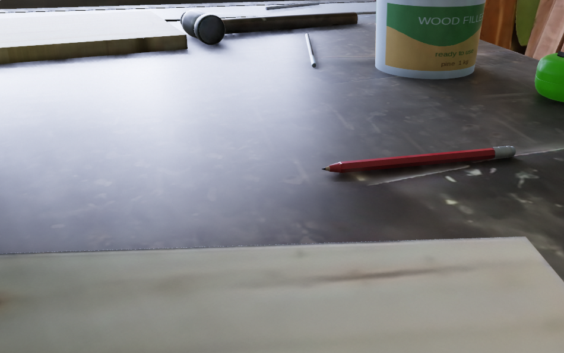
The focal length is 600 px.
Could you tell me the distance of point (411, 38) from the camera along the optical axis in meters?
0.565

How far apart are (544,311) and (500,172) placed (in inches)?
6.73

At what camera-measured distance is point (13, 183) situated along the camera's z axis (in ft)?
1.162

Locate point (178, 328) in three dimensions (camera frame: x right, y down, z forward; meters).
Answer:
(-0.035, 0.051, 0.201)

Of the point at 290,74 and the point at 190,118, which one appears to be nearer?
the point at 190,118

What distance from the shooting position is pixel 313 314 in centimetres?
20.7

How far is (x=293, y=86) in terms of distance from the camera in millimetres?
553

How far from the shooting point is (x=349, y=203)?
1.069 ft

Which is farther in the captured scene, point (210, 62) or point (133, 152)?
point (210, 62)

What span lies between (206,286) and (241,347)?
0.039 metres

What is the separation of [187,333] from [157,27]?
0.611 m

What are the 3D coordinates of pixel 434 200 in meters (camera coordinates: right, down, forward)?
(0.085, 0.013, 0.328)

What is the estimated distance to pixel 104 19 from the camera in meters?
0.805

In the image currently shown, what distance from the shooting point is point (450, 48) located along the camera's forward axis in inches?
22.19

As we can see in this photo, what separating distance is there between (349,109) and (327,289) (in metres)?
0.284

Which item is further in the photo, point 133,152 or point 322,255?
point 133,152

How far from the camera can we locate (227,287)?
0.223 meters
